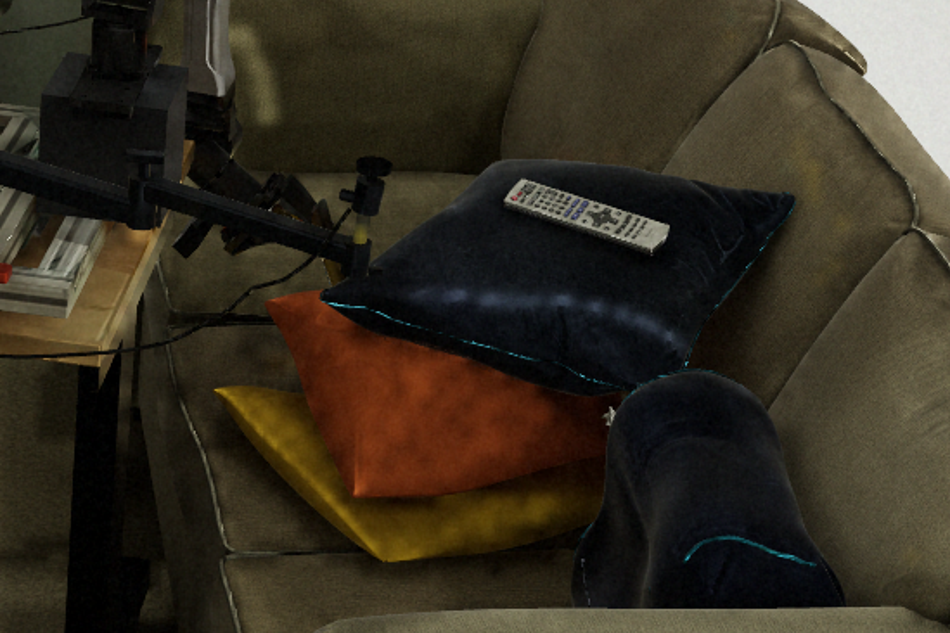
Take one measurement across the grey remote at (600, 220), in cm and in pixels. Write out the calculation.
Real size ≈ 19.4 cm
Edge pixels: (510, 191), (664, 242)
Apparent size = √((664 - 510)² + (242 - 191)²) = 162 px
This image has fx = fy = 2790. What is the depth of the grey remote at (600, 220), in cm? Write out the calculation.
Distance from the camera = focal length · real size / apparent size = 2790 · 19.4 / 162 = 334.1 cm
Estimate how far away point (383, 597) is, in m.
3.047
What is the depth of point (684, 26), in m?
3.779
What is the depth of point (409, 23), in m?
4.083
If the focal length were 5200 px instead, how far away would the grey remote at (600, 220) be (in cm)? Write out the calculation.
Distance from the camera = focal length · real size / apparent size = 5200 · 19.4 / 162 = 622.7 cm
